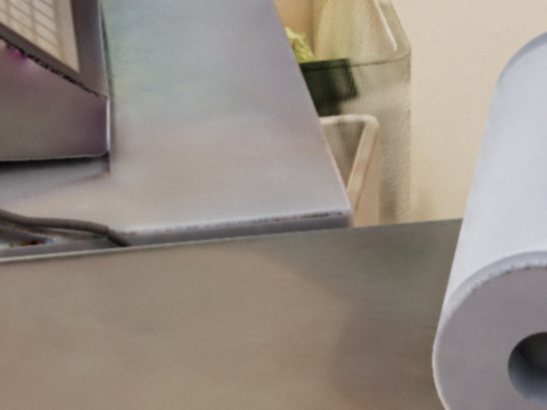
- How far does the camera sit from point (423,333), in feet?
- Roughly 8.3 ft
- How far into the scene is point (387,364), counting from the camera, in feet?
- Roughly 8.2 ft
- How far from the camera would you say point (517,45) is, in feet?
- Roughly 16.2 ft
- Please tell me the depth of point (218,276) as seen from the camera. Answer in feet.
- Roughly 8.5 ft
- At what distance from the camera does point (182,358) appear, in feet?
- Roughly 8.2 ft
- Q: distance between point (387,364) and point (235,297), in feet?
- Roughly 0.4 ft
- Can you tell how far point (430,339) is from the camera, in feet?
- Roughly 8.2 ft
